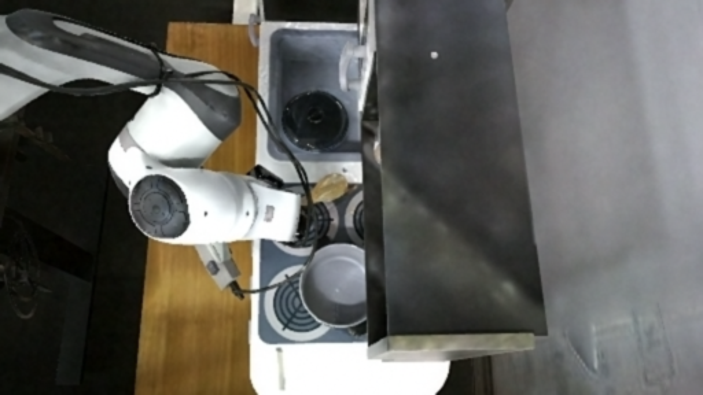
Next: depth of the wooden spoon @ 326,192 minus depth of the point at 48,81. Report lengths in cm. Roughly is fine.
My estimate is 41 centimetres.

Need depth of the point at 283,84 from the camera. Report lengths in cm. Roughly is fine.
Around 109 centimetres.

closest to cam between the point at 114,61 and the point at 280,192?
The point at 114,61 is nearer the lens.

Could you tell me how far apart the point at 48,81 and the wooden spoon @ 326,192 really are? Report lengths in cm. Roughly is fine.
It's about 48 centimetres.

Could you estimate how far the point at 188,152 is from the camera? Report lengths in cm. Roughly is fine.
Its depth is about 66 centimetres.

